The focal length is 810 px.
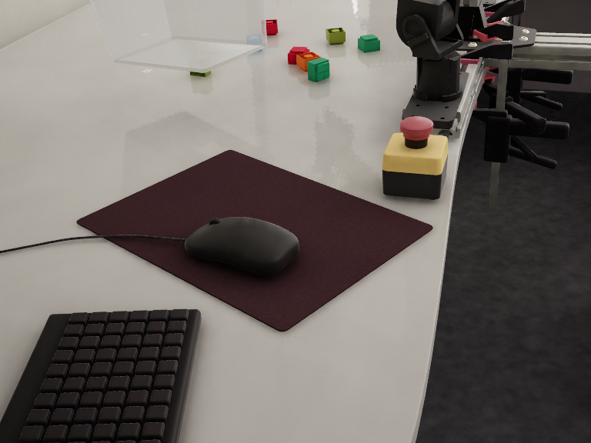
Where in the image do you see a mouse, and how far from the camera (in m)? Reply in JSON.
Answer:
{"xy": [256, 244], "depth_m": 0.844}

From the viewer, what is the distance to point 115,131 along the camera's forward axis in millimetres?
1227

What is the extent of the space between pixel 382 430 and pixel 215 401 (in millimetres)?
146

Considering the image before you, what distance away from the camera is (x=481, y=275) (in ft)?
7.06

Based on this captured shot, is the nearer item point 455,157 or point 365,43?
point 455,157

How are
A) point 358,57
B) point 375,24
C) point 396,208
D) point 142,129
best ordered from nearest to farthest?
point 396,208
point 142,129
point 358,57
point 375,24

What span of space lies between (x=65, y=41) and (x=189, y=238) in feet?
3.00

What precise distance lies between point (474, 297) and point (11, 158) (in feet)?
4.22

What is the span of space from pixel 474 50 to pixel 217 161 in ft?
1.54

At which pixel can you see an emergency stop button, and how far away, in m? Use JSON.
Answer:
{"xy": [413, 174], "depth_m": 0.970}

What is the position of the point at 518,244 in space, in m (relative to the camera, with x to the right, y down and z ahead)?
(0.627, 0.064, 2.279)

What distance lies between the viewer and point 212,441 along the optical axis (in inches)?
25.73

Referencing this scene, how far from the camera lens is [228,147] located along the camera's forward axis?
1.15 metres

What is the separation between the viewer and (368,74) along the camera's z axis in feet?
4.54

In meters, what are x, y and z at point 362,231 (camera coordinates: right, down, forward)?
(0.076, 0.012, 0.924)

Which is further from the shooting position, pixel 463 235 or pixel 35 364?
pixel 463 235

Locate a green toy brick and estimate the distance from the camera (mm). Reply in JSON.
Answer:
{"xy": [315, 67], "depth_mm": 1353}

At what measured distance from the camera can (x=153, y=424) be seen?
0.64m

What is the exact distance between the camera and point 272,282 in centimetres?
84.3

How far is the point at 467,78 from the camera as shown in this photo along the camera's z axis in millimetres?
1219
